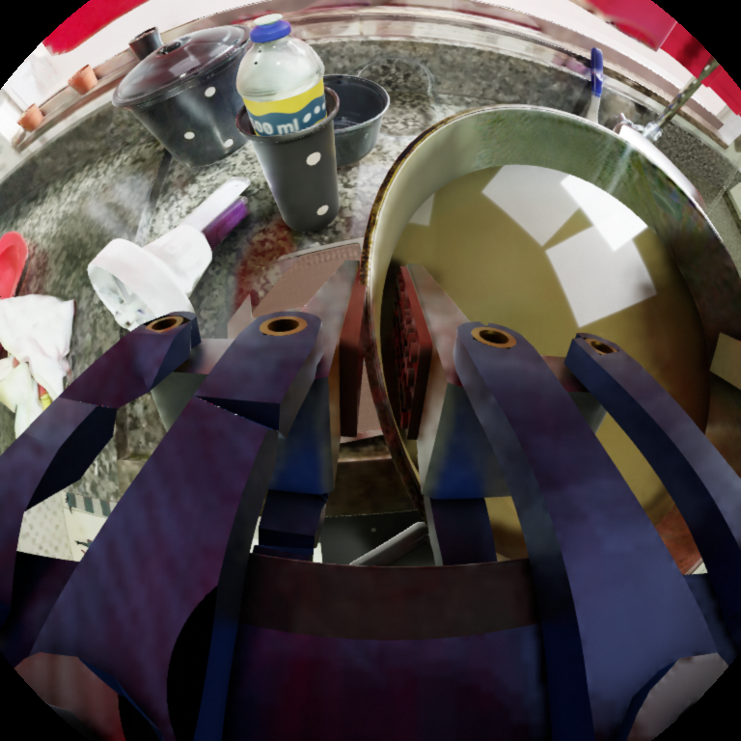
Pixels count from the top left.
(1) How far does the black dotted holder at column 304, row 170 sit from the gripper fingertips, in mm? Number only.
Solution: 197
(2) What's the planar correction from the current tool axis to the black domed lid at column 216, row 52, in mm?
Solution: left by 169, up by 216
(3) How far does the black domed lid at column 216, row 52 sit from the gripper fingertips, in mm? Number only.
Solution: 360
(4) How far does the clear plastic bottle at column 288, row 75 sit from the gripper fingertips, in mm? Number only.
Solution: 172
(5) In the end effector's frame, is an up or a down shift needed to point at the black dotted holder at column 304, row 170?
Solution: up
